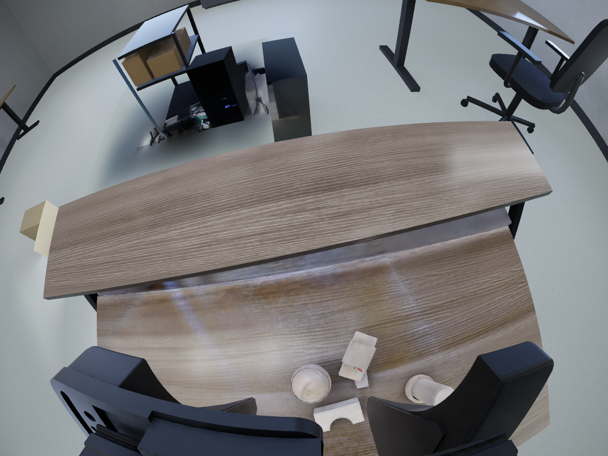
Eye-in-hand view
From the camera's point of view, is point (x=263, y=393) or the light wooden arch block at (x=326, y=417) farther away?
point (x=263, y=393)
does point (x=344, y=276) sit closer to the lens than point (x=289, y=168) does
no
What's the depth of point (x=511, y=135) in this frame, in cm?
about 31.3 cm
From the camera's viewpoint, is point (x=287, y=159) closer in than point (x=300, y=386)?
no
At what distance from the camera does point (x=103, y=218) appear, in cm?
about 30.5 cm
